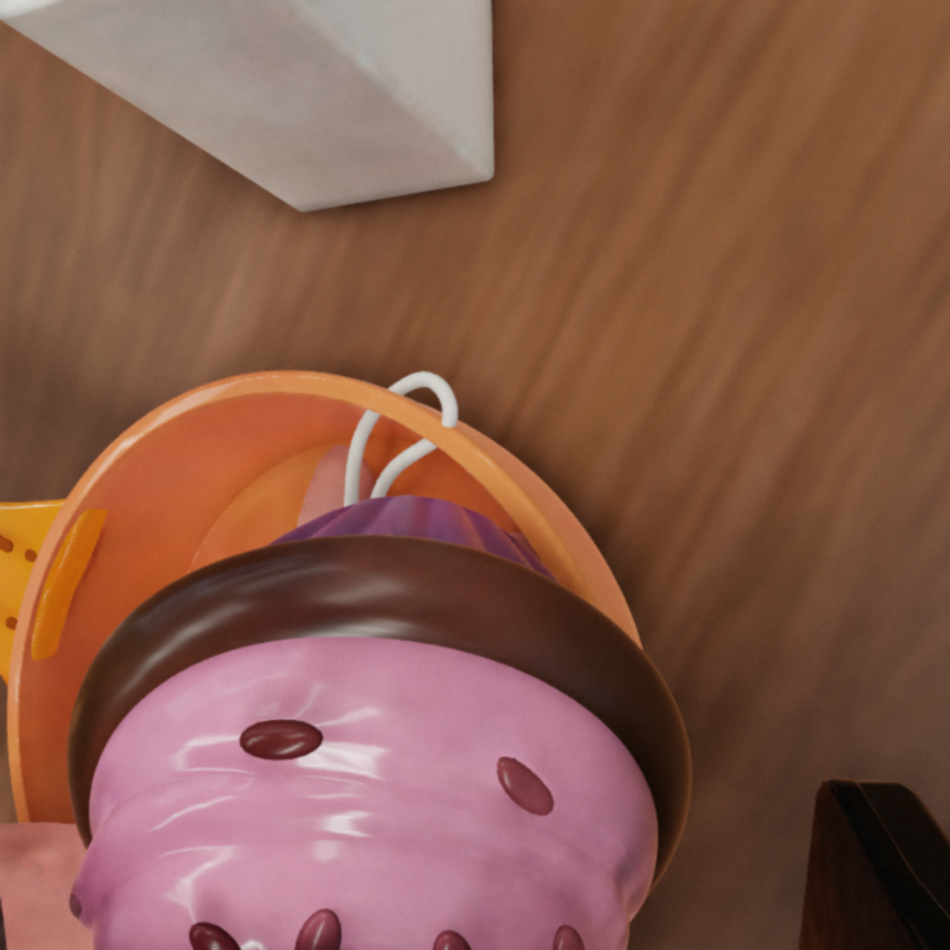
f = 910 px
Operator: How far should you strafe to line up with point (763, 207)? Reply in plain English.
Robot: Roughly 0.043 m to the right.
Operator: How far should you strafe to line up with point (71, 403)? Reply in plain English.
Robot: Roughly 0.066 m to the left.
Operator: How far should you strafe to line up with point (817, 191)? Reply in plain English.
Robot: Roughly 0.049 m to the right.
Operator: in my own camera frame should I move up or down so I'm pointing straight at point (763, 207)
Reply in plain English.
Robot: Looks like up.
